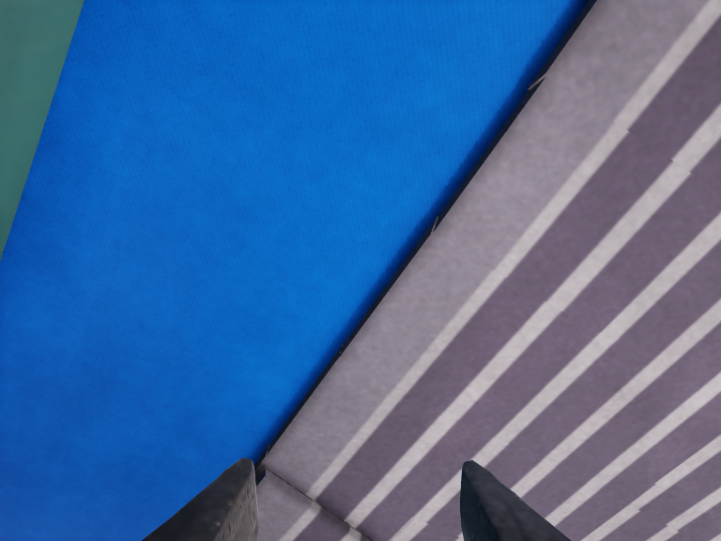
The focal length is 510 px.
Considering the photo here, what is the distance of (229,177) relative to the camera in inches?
6.65

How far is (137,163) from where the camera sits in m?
0.167

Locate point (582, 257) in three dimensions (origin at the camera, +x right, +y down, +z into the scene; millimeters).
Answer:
(76, -4, 175)

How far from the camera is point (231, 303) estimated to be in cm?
19.2

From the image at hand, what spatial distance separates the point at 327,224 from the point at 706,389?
16.3 cm

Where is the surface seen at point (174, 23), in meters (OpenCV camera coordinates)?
(-0.054, -0.072, 0.148)

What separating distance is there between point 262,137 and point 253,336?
0.078 m

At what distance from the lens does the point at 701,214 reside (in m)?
0.167

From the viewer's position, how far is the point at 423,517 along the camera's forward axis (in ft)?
0.782

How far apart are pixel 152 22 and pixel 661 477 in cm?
26.4

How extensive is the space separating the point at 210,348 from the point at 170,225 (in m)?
0.053

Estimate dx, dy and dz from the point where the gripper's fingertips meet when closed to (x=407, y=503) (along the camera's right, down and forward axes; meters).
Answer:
(0.022, 0.068, 0.145)

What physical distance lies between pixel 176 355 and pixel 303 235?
0.246 ft

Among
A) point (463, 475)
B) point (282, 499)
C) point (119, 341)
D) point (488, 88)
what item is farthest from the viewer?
point (282, 499)

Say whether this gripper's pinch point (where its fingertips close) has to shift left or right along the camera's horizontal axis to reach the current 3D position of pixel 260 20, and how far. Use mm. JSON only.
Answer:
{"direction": "left", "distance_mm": 29}

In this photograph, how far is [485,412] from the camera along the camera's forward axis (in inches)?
8.19

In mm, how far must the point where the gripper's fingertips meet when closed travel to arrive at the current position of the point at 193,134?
122

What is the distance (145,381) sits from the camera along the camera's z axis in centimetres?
21.0

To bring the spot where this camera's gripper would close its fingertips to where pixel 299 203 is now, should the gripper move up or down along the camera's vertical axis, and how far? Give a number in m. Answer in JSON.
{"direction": "up", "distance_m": 0.062}

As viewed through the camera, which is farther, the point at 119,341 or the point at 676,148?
the point at 119,341

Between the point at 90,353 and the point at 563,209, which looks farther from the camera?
the point at 90,353

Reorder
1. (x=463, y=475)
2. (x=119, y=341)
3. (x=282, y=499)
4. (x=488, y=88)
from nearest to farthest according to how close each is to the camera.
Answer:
(x=463, y=475), (x=488, y=88), (x=119, y=341), (x=282, y=499)

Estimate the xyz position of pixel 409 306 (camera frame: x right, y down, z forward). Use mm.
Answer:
(18, 13, 185)

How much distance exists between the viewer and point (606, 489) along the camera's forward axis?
22.8cm

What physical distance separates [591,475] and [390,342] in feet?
0.377

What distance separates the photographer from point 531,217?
0.169 meters

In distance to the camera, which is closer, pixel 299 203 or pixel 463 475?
pixel 463 475
